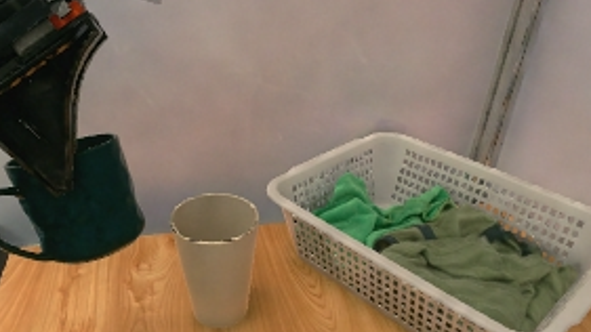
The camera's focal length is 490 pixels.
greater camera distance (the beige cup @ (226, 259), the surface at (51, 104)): The beige cup @ (226, 259).
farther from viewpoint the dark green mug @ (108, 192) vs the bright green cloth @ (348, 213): The bright green cloth.
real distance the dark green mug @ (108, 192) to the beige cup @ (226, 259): 13 centimetres.
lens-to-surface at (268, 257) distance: 62 centimetres.
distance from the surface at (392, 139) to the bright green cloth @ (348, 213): 16 centimetres.
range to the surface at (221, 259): 45 centimetres.
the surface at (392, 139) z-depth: 73 centimetres.
